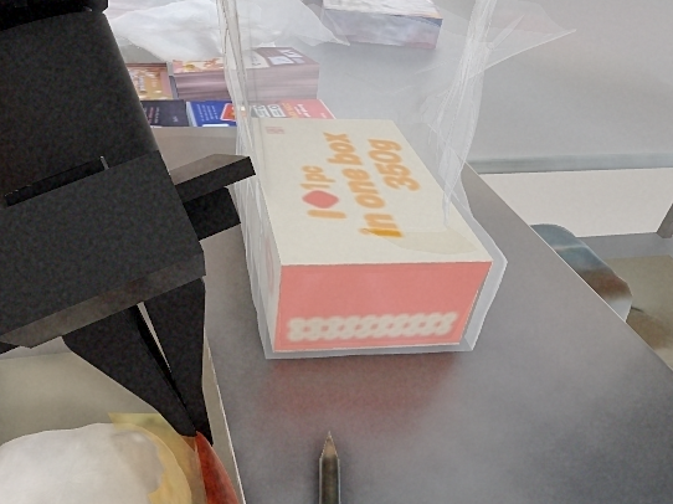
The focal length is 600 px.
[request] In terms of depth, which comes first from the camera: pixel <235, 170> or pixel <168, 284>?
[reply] pixel <168, 284>
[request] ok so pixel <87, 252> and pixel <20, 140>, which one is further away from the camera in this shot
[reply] pixel <20, 140>
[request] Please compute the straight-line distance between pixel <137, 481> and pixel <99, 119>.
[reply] 4.4 inches
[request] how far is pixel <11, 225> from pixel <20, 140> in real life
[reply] 2.8 inches
